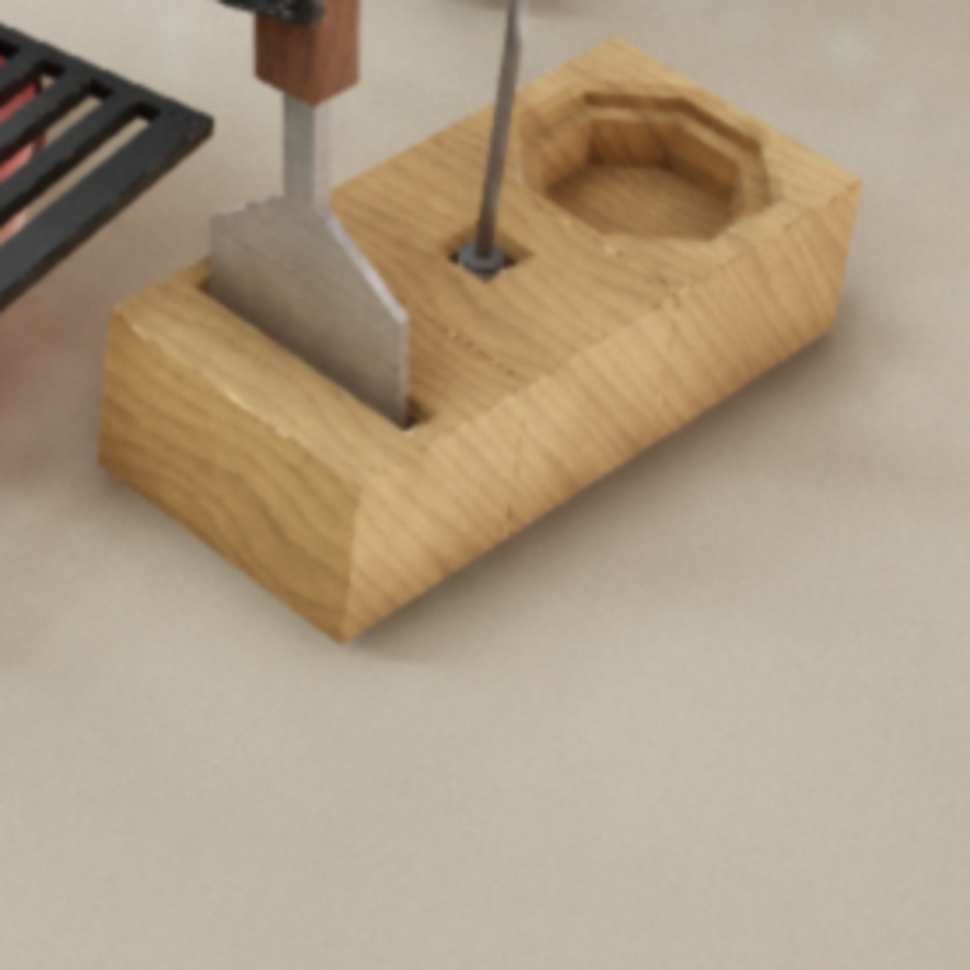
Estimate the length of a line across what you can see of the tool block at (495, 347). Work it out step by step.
True span ≈ 8.3 cm
Endpoints: (378, 165), (585, 486)
Apparent span = sqrt((585 - 378)^2 + (486 - 165)^2) = 382 px
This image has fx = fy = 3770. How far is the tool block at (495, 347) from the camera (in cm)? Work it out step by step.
Distance = focal length * true span / apparent span = 3770 * 8.3 / 382 = 81.9 cm
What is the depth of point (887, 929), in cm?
70.5
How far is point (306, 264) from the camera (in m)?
0.760
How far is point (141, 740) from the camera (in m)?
0.735
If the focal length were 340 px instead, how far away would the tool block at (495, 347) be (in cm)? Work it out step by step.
Distance = focal length * true span / apparent span = 340 * 8.3 / 382 = 7.4 cm
